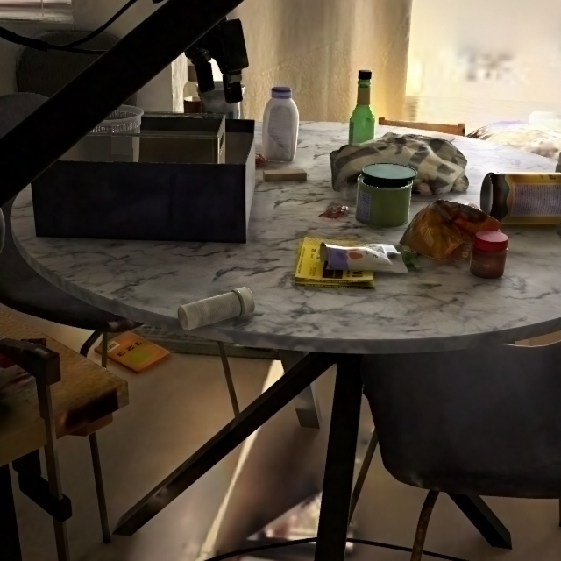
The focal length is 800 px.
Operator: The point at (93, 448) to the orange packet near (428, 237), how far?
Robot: 0.85 metres
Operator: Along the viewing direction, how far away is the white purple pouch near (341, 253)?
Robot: 1.07 metres
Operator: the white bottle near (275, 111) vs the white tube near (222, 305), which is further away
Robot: The white bottle
